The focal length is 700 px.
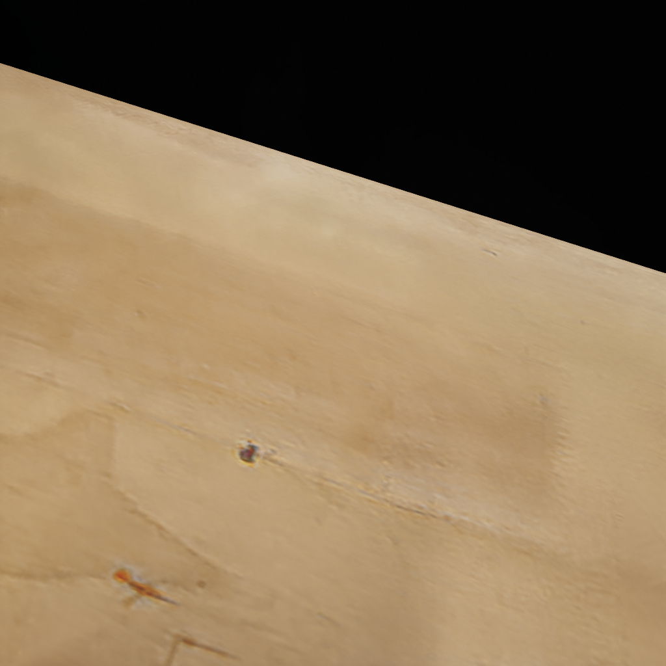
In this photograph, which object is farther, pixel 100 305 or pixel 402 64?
pixel 402 64

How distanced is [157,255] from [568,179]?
1.224 ft

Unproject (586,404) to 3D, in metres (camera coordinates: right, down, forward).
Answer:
(0.086, 0.024, 0.239)

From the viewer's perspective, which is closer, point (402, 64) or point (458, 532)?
point (458, 532)

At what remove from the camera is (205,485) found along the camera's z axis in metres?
0.194

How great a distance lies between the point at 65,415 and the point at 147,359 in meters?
0.030

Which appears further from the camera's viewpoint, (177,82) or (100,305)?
(177,82)

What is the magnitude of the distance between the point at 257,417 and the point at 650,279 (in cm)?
18.1

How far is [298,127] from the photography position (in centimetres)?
59.7

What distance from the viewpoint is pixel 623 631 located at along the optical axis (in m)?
0.187

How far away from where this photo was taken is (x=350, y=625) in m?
0.175

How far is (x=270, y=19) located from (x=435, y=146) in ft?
0.522

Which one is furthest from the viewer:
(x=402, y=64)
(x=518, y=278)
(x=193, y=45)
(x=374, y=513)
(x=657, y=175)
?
(x=193, y=45)

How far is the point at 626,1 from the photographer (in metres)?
0.435

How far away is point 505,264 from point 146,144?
0.156 meters

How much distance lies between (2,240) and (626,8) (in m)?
0.394

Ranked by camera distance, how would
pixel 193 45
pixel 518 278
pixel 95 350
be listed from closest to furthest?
pixel 95 350 < pixel 518 278 < pixel 193 45

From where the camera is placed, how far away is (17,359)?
0.691 ft

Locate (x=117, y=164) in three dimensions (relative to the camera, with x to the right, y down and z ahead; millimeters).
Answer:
(-86, -68, 281)

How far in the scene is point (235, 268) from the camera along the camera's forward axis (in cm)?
25.3

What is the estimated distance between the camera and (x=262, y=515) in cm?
19.1

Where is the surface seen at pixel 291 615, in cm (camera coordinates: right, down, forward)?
(-1.0, 7.0, 17.4)

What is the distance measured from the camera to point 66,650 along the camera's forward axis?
16.0 centimetres
